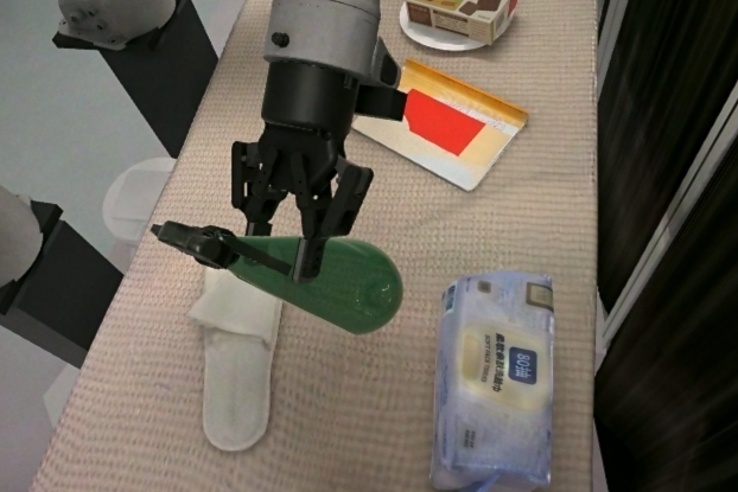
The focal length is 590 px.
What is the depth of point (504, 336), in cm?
57.2
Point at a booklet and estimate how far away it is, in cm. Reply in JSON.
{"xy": [468, 177], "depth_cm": 78.0}
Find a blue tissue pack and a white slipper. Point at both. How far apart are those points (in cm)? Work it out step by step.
Blue tissue pack: pixel (492, 458), depth: about 50.8 cm
White slipper: pixel (237, 340), depth: about 71.7 cm
Gap in the image plane: about 26.0 cm
Depth gap = 71.7 - 50.8 = 20.9 cm
Straight-line distance = sqrt(gap in the image plane^2 + depth gap^2) = sqrt(26.0^2 + 20.9^2) = 33.4 cm
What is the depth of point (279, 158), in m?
0.482
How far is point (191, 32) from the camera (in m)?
1.136
